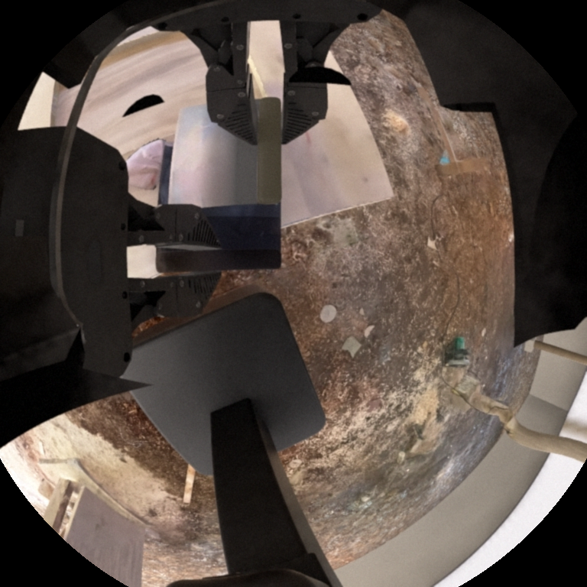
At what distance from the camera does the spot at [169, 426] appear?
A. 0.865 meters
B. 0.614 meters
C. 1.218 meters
B. 0.614 meters
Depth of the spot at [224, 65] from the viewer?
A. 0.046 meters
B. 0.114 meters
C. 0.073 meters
C. 0.073 meters
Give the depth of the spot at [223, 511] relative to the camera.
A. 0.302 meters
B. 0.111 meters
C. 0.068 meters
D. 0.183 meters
A. 0.302 meters
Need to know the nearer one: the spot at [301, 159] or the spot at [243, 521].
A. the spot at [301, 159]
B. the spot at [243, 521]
A. the spot at [301, 159]
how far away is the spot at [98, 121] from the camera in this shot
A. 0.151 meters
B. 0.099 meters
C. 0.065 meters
A. 0.151 meters
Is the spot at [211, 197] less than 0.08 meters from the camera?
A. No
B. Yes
A. No
